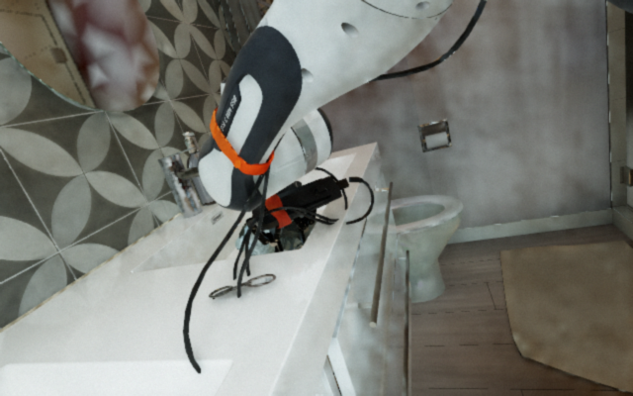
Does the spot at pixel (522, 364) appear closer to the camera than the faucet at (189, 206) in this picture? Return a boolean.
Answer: false
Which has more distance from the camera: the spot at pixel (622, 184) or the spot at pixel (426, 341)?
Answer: the spot at pixel (622, 184)
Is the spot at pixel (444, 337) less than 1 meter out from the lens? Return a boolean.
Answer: false
